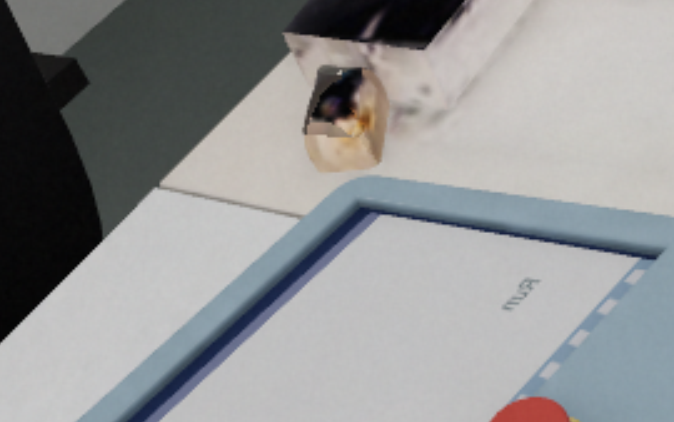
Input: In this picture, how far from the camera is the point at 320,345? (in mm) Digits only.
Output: 601
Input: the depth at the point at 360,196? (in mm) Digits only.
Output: 662
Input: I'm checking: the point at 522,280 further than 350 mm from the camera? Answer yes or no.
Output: yes
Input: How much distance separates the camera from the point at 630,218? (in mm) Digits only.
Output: 577
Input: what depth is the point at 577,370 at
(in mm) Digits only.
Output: 525
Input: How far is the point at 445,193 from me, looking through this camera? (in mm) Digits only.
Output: 638
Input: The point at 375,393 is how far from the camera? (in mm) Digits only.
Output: 567
